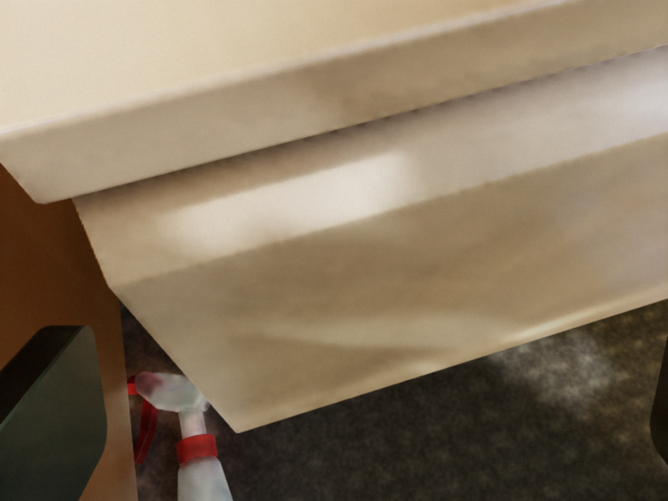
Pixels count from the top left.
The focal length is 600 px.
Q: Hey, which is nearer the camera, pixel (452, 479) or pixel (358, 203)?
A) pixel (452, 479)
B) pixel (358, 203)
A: B) pixel (358, 203)
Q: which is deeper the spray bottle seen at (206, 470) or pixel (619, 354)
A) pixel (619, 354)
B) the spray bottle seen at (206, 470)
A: A) pixel (619, 354)
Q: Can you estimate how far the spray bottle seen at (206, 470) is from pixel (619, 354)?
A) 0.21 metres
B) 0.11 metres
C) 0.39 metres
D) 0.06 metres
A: C) 0.39 metres
